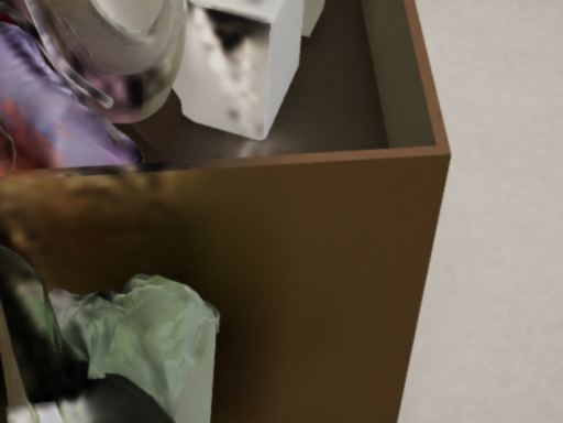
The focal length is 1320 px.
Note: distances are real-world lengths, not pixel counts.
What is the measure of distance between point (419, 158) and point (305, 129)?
0.137 m

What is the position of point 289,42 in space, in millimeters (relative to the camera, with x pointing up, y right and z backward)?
(89, 4, -694)

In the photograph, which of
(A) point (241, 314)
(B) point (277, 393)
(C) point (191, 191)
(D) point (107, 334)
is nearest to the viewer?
(D) point (107, 334)

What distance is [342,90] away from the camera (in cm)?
72.8

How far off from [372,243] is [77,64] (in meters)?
0.158

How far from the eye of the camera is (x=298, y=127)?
0.705 meters

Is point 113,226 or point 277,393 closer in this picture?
point 113,226

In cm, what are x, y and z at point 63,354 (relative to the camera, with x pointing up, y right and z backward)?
(-5.7, -8.7, -52.7)

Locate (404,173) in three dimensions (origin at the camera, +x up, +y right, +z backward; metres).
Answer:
(0.017, 0.054, -0.583)

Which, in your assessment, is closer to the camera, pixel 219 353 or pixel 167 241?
pixel 167 241

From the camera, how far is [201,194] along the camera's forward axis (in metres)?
0.574

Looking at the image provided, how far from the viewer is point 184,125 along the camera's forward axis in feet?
2.301

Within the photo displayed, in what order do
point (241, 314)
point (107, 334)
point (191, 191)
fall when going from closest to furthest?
point (107, 334) → point (191, 191) → point (241, 314)

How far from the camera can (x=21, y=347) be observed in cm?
53.3

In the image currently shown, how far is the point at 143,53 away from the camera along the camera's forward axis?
1.895 ft

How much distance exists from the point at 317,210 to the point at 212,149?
11.5 cm

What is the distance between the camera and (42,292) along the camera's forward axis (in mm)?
535

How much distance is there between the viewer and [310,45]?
755mm

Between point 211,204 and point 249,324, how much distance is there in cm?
8.7

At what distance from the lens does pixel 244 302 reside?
63.1 cm

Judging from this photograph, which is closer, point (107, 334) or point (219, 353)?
point (107, 334)

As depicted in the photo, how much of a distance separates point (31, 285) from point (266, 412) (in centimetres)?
20.2

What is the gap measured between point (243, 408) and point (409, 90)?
0.188 meters
